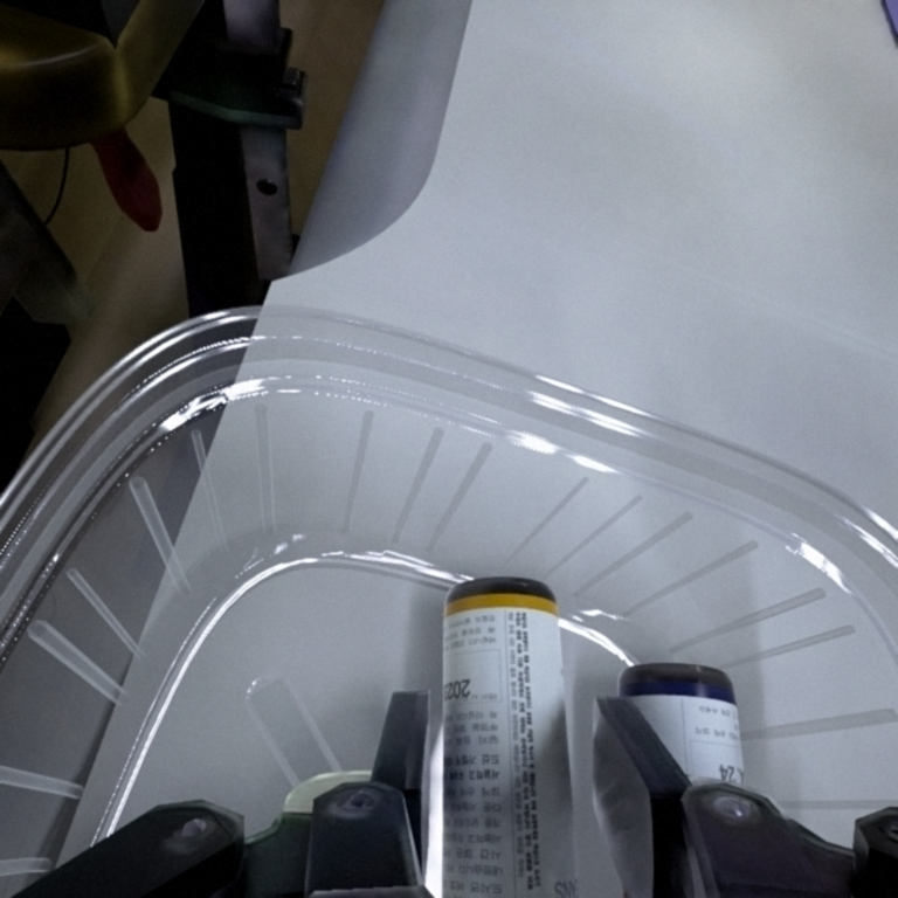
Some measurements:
- pixel (646, 34) L/R of the gripper: right
- tool-frame move to pixel (616, 23): 6.3 centimeters to the right, 23.9 centimeters up, 17.0 centimeters forward
- gripper line-up move for pixel (681, 62): 9.1 centimeters to the right, 22.2 centimeters up
- pixel (646, 34) up/down offset (gripper frame): 23.6 centimeters up
- pixel (681, 62) depth from viewpoint: 29.1 centimeters
- forward TCP travel left to pixel (646, 34): 17.2 centimeters
